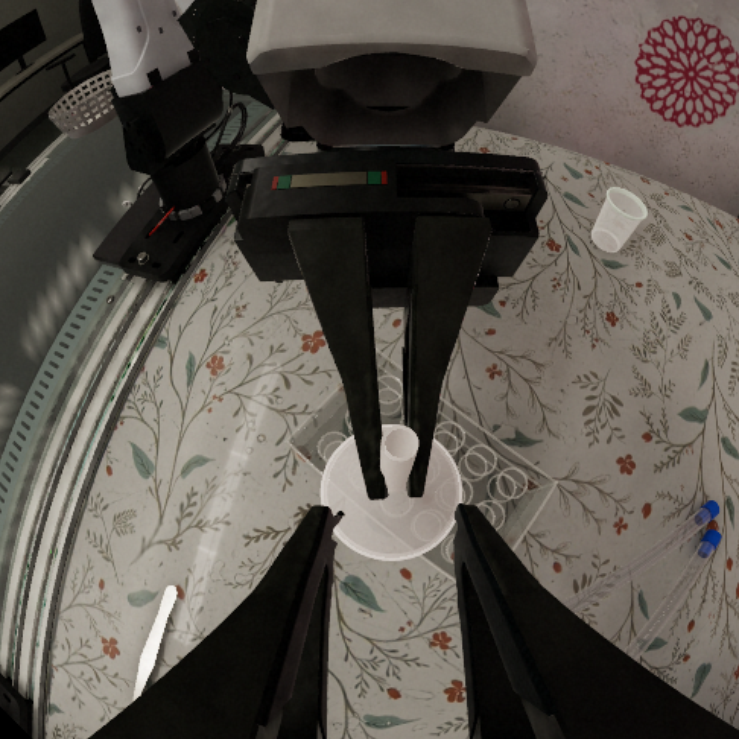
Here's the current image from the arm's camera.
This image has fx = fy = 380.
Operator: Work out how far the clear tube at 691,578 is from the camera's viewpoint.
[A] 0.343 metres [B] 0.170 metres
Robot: [B] 0.170 metres
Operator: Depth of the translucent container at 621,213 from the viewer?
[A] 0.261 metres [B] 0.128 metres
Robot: [A] 0.261 metres
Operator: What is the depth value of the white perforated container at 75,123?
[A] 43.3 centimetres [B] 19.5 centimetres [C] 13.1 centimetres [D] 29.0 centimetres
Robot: [A] 43.3 centimetres
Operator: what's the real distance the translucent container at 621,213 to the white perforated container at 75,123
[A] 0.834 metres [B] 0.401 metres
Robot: [A] 0.834 metres
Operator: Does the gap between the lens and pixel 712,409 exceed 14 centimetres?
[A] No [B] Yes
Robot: [B] Yes
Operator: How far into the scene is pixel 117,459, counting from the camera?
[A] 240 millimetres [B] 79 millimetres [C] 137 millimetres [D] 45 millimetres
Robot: [A] 240 millimetres
